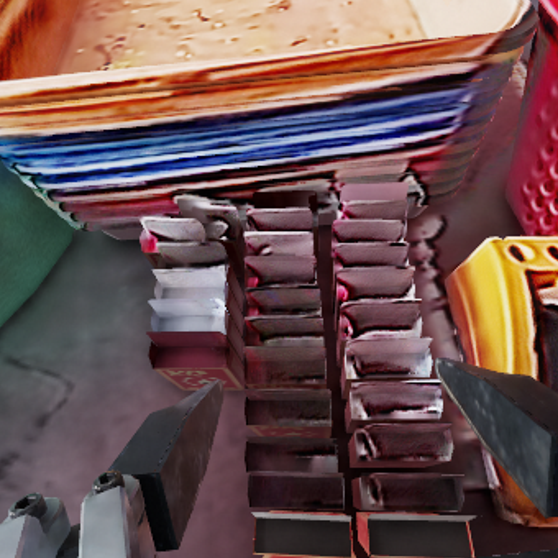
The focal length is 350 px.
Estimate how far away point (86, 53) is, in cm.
35.8
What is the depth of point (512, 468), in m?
0.086
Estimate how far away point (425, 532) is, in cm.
20.5
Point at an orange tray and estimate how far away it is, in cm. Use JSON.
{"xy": [194, 0], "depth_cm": 39.1}
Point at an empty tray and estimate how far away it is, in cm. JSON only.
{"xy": [478, 69], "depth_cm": 22.5}
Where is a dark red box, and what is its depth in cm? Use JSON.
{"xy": [383, 452], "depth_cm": 23.7}
